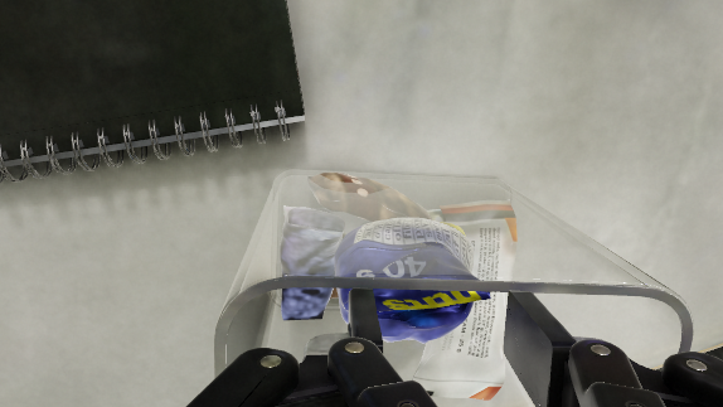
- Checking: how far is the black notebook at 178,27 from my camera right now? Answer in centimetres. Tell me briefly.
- Close to 25.3 cm.
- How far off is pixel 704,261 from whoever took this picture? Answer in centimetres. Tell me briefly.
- Around 35.2 cm.
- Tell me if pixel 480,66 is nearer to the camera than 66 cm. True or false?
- True
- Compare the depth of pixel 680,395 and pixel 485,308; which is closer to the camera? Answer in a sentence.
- Pixel 680,395 is in front.
